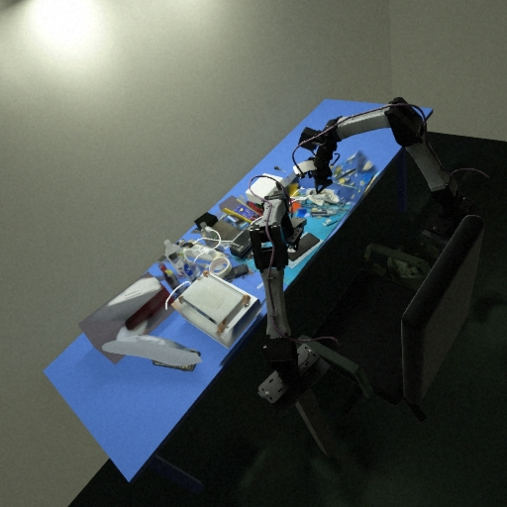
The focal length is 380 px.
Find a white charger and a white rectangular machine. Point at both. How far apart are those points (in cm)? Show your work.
White charger: at (196, 250), depth ≈ 157.3 cm
White rectangular machine: at (227, 301), depth ≈ 128.3 cm
Offset across the image ≈ 23.0 cm
Depth offset = 157.3 - 128.3 = 29.0 cm
Total distance = √(offset across the image² + depth offset²) = √(23.0² + 29.0²) = 37.0 cm
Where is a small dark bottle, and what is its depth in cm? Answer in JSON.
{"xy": [168, 274], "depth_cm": 144.4}
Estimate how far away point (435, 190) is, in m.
1.260
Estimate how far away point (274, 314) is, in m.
1.051
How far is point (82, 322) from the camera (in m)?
1.394
